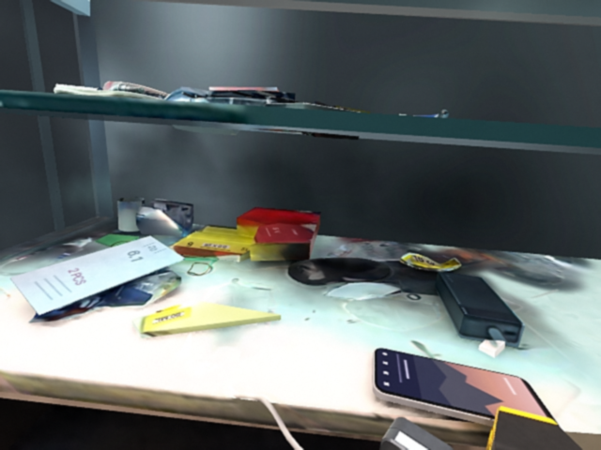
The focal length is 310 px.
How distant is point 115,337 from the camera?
33.0cm

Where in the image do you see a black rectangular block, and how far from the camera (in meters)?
[473, 313], 0.368 meters

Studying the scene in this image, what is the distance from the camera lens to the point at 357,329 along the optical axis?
37.5 cm

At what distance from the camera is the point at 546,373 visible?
0.32 metres

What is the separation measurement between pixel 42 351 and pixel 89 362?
0.05m

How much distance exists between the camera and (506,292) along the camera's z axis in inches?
19.63

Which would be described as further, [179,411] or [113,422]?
[113,422]

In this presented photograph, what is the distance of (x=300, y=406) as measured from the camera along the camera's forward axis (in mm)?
264

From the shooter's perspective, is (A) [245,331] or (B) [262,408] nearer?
(B) [262,408]

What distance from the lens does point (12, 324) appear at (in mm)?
339

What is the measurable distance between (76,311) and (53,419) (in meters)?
0.38

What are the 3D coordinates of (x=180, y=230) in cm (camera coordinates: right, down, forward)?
(-24.3, 1.0, 63.6)

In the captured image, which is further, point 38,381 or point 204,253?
point 204,253

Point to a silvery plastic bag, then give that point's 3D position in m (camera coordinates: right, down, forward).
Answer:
(153, 215), at (-0.298, -0.020, 0.635)

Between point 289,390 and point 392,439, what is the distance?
10.7cm

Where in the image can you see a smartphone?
[388, 372]

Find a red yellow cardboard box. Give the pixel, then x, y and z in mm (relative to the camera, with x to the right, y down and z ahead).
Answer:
(291,227), at (-16, 4, 571)

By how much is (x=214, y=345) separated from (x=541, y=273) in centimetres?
60.5

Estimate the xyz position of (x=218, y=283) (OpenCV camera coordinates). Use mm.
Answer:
(-121, 87, 461)

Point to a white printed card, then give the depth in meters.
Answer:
(124, 268), 0.415 meters

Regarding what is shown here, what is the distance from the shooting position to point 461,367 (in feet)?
1.02

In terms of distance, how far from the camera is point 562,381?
315 mm
